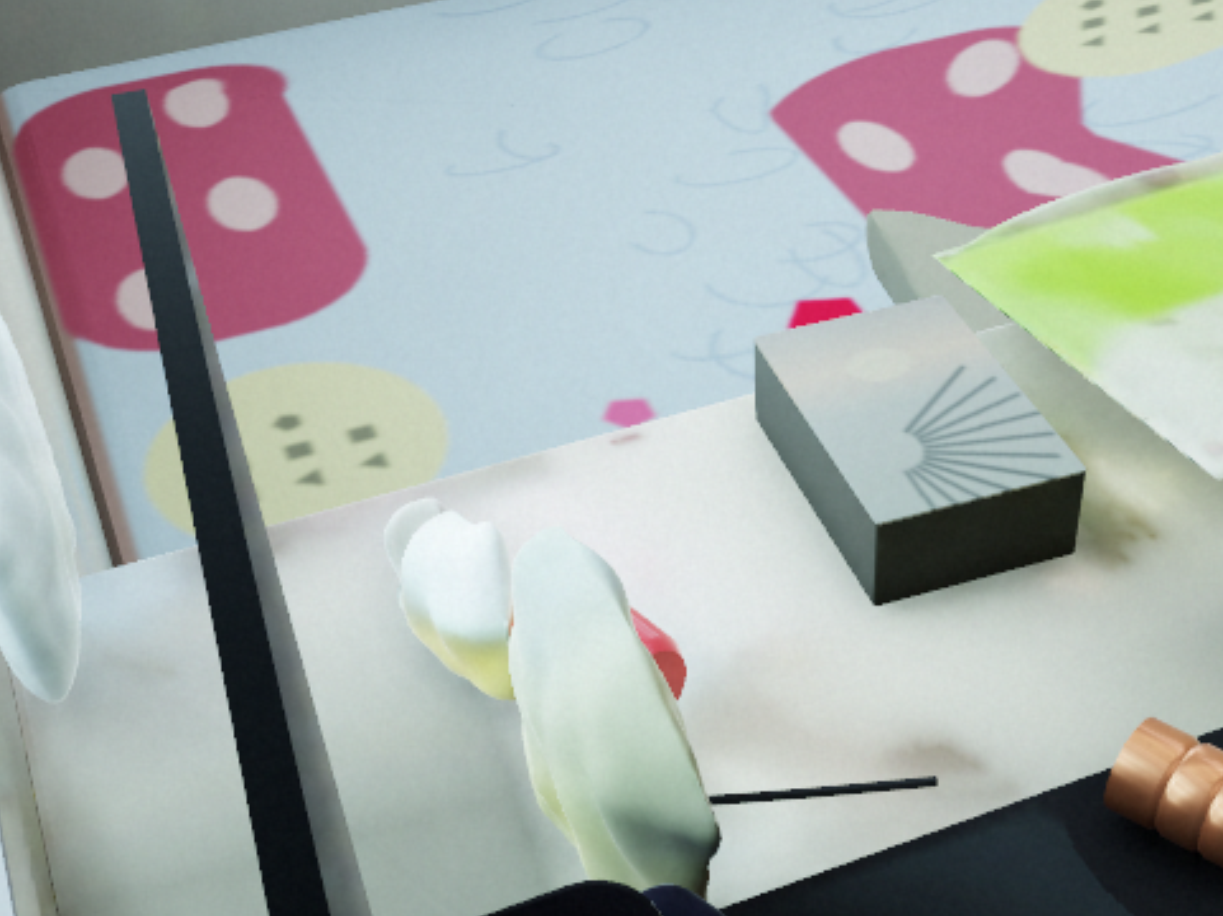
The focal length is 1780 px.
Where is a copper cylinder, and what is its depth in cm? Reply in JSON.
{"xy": [1158, 772], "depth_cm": 36.9}
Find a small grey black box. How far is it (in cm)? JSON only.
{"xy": [896, 410], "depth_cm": 45.5}
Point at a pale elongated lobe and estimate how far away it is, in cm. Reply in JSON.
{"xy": [619, 744], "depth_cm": 32.0}
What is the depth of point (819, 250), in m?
1.551
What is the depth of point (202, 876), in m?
0.385
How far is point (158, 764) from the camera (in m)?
0.409
